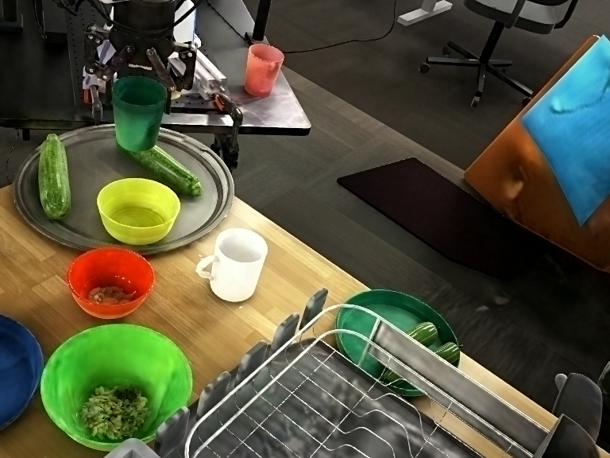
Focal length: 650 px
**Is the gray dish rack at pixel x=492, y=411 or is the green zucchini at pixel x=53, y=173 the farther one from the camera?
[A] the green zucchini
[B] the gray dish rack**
[A] the green zucchini

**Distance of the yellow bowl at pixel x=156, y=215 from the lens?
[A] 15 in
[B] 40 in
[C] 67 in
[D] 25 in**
[B] 40 in

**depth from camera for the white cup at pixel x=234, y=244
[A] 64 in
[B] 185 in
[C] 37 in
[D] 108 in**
[C] 37 in

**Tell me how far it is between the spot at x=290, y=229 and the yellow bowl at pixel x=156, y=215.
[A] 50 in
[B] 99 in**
[A] 50 in

